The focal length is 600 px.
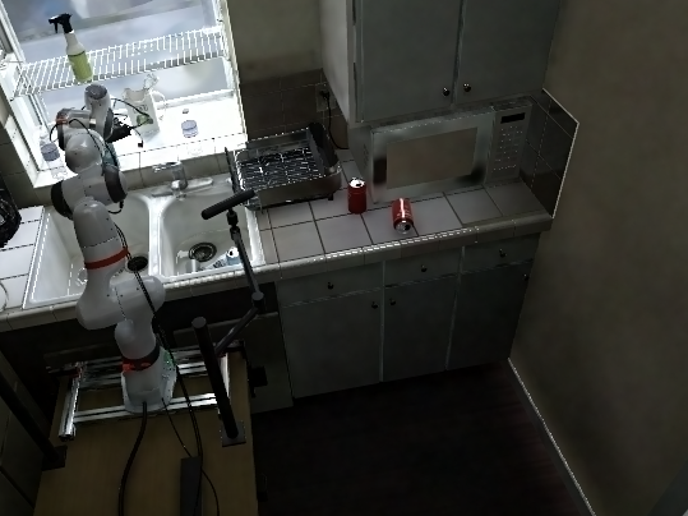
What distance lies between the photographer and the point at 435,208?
216.3 cm

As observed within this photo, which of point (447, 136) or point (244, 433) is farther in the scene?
point (447, 136)

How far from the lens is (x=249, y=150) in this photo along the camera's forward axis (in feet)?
7.617

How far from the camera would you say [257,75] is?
2.134m

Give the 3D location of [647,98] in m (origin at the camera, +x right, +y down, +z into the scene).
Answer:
(0.706, -0.381, 1.558)

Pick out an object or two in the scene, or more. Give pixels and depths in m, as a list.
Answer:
- cupboard door [484, 321]: 2.457 m
- wire shelf [184, 41]: 2.319 m

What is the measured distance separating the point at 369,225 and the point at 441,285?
357mm

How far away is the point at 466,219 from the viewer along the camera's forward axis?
2.121 m

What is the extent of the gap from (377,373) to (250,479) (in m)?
0.976

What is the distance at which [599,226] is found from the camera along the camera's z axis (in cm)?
186.9

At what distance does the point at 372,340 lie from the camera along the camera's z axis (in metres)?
2.385

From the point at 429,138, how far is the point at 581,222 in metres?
0.520

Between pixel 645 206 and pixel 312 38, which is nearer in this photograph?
pixel 645 206

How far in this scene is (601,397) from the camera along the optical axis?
81.05 inches

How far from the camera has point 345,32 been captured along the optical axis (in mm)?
1708

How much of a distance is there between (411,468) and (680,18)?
5.791ft

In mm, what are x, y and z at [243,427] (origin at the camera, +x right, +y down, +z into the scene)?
(-304, 500, 1769)

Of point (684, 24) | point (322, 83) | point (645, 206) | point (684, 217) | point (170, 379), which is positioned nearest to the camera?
point (684, 24)
